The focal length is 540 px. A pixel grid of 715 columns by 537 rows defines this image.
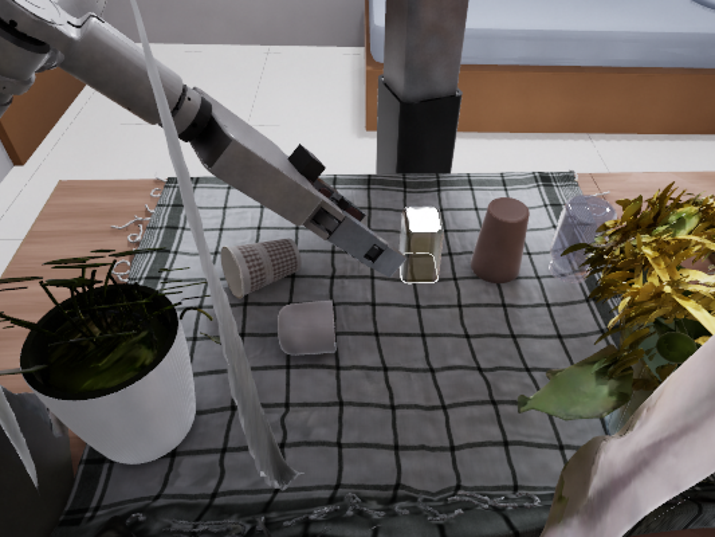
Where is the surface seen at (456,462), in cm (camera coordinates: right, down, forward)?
(11.0, 21.5, 59.5)

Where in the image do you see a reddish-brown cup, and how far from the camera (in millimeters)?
(491, 245), 752 millimeters

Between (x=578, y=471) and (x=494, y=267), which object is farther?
(x=494, y=267)

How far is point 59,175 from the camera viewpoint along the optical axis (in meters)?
2.264

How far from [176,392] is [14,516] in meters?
0.170

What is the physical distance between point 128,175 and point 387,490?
204.6cm

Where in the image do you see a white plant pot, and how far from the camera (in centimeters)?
(142, 412), 52.2 centimeters

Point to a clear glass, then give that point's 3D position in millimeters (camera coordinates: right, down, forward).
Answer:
[421,220], at (89, -66, 744)

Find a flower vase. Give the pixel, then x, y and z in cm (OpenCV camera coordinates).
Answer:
(604, 385), at (21.3, 10.1, 45.6)

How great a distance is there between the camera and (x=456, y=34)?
102.2 cm

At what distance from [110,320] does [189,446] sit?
168mm

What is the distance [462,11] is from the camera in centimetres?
99.4

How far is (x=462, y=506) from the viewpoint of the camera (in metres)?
0.533

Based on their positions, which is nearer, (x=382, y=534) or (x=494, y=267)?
(x=382, y=534)

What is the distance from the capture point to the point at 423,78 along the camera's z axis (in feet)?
3.480

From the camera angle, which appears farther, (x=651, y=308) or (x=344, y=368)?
(x=344, y=368)

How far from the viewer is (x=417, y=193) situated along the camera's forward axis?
945 mm

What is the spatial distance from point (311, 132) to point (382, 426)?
2.061 meters

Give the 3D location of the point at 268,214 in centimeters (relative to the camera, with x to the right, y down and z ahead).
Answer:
(-14.6, -9.0, 90.6)

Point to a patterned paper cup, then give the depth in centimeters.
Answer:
(244,261), 73.2 centimeters

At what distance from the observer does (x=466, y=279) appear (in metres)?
0.796

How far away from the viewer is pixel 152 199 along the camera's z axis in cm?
94.3
